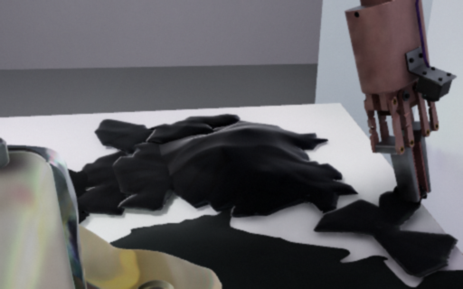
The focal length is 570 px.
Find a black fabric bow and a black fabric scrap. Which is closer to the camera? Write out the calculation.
Black fabric bow: at (364, 219), depth: about 57.3 cm
Black fabric scrap: at (148, 173), depth: about 64.7 cm
Comparison: 57.3 < 64.7
Closer: black fabric bow
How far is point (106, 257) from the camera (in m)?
0.32
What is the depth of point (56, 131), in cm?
77.8
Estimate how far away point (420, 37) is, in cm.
54.2
